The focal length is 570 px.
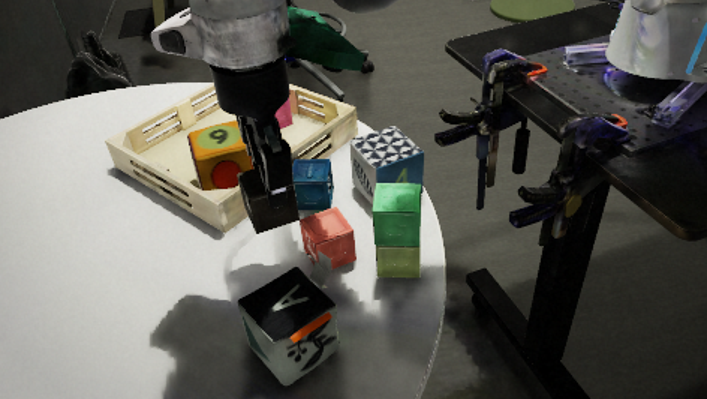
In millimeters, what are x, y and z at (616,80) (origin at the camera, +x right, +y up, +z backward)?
(424, 192, -918)

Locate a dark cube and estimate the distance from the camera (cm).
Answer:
[256, 212], 63.9 cm

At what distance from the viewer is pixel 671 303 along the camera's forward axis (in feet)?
5.14

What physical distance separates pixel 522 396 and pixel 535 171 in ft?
3.03

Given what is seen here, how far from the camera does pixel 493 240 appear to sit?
70.68 inches

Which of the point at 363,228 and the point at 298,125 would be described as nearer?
the point at 363,228

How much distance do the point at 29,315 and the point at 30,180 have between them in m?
0.31

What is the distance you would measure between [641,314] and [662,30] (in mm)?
986

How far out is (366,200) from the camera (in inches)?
32.57

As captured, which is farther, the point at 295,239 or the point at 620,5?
the point at 620,5

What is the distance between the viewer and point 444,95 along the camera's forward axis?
251.8cm

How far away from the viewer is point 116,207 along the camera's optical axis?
853 mm

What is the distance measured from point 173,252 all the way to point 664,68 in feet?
2.44

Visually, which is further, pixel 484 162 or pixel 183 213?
pixel 484 162

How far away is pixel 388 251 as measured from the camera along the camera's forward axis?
2.241 ft

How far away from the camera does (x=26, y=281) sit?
29.30 inches

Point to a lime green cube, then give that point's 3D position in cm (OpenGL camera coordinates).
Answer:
[400, 266], at (5.8, -8.2, -69.7)

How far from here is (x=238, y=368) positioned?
0.62 metres

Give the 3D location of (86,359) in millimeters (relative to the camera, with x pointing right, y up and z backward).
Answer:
(-306, -182, -641)
